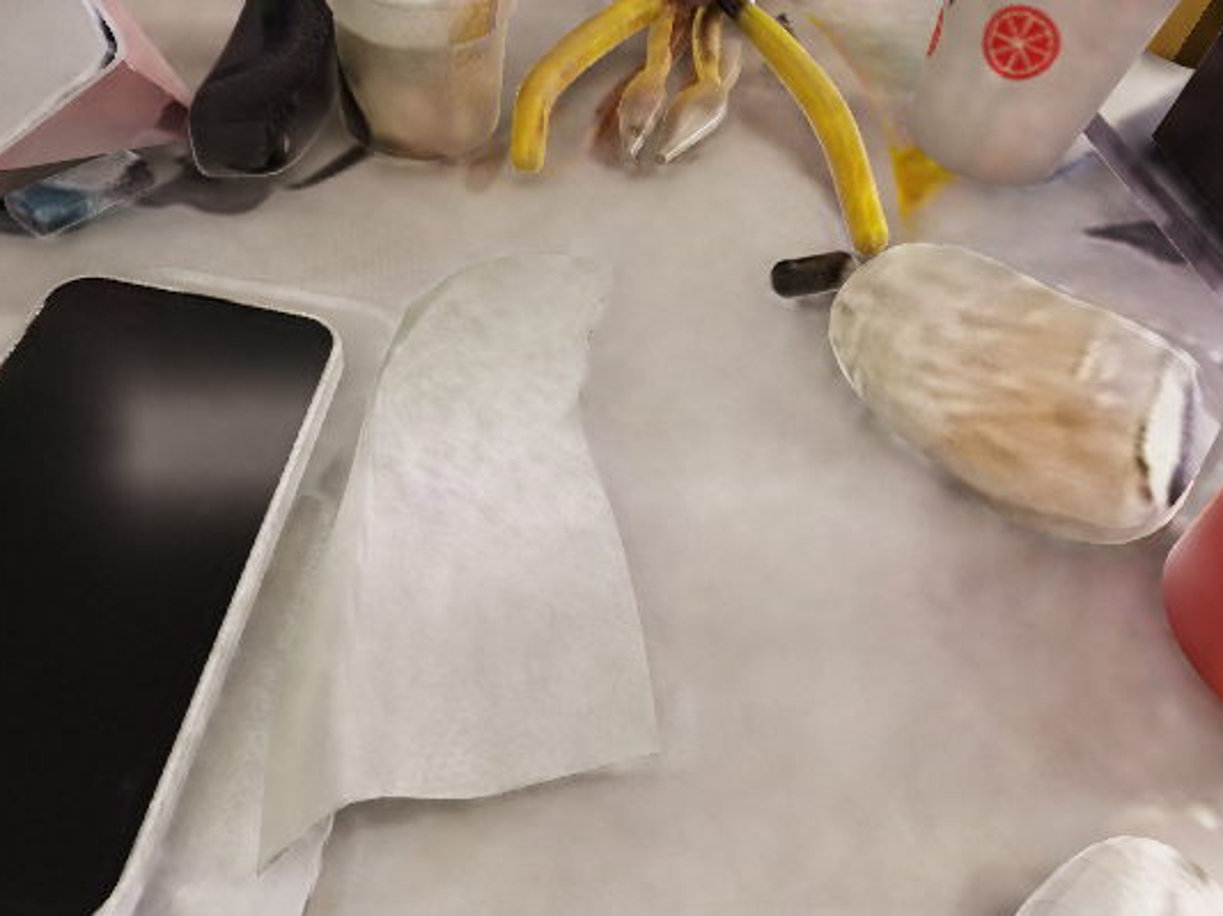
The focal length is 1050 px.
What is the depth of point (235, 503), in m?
0.22
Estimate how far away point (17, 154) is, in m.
0.28
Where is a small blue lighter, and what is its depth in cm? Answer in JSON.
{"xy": [65, 191], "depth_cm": 27.3}
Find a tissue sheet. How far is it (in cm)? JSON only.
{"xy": [441, 588], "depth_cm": 21.0}
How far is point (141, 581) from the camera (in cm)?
20.2
